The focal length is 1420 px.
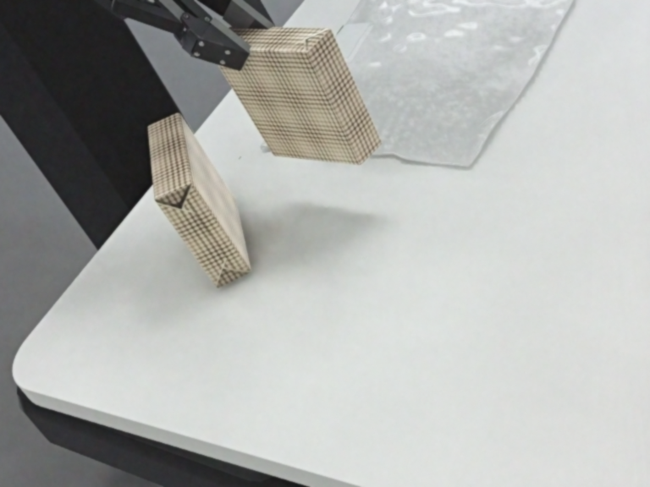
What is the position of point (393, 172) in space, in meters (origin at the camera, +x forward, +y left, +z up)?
(1.126, -0.054, 0.057)

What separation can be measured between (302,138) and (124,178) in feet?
2.776

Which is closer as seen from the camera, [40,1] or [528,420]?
[528,420]

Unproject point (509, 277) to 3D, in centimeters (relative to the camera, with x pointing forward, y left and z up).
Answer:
(98.5, -12.7, -2.4)

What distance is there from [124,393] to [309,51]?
0.293 m

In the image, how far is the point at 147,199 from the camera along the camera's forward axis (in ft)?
4.085

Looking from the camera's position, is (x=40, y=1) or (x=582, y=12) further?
(x=40, y=1)

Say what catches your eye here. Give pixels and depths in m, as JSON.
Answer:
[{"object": "beige plaid box", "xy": [331, 111], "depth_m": 1.021}]

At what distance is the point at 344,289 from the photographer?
104.8 centimetres

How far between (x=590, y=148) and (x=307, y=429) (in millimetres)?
298

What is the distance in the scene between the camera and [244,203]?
118.0 cm

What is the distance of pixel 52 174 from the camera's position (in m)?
1.964

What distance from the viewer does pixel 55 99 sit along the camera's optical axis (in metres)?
1.788

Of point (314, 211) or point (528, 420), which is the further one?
point (314, 211)

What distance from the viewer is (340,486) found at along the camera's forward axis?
921mm

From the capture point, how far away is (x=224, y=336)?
1067 mm

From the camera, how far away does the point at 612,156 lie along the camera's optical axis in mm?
1030

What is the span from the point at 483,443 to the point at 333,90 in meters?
0.282
